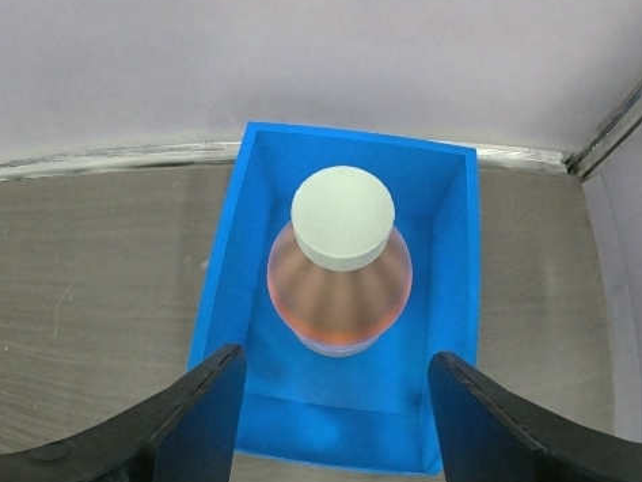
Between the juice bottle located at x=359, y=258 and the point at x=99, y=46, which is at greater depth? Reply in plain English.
That's the point at x=99, y=46.
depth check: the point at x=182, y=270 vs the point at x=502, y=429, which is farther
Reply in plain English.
The point at x=182, y=270, I'd say.
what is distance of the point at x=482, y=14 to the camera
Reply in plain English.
It's roughly 0.238 m from the lens.
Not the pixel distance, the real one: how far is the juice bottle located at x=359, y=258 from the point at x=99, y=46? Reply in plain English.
I get 0.306 m.
